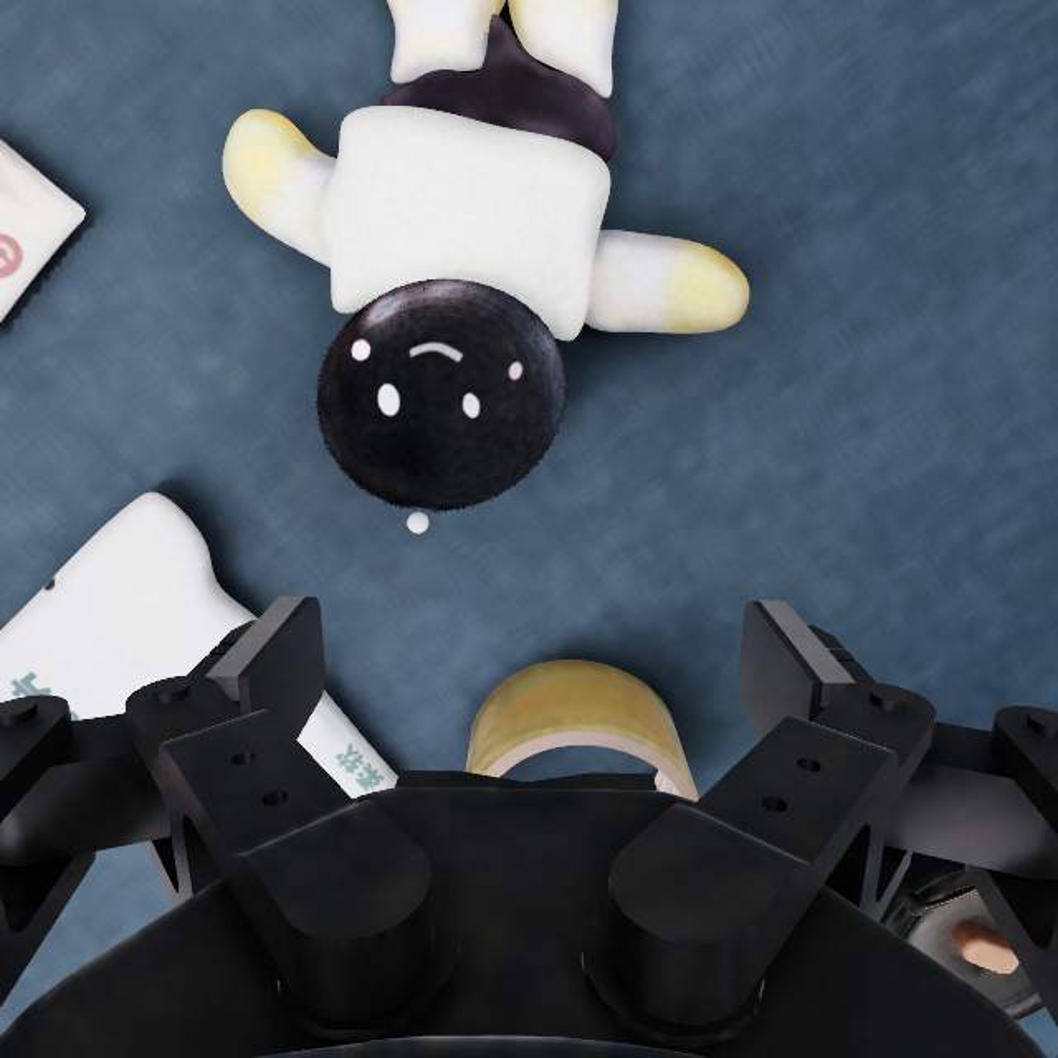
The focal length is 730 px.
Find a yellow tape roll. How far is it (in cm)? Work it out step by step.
Pixel: (629, 708)
Edge pixels: (478, 710), (677, 735)
Size in the image = sqrt((677 - 478)^2 + (735 - 710)^2) = 201 px
Actual size ≈ 8.3 cm
Distance from the camera = focal length * actual size / size in the image = 730 * 8.3 / 201 = 30.1 cm
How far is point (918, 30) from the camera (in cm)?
24.7
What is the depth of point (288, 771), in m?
0.08
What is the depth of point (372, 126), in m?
0.22
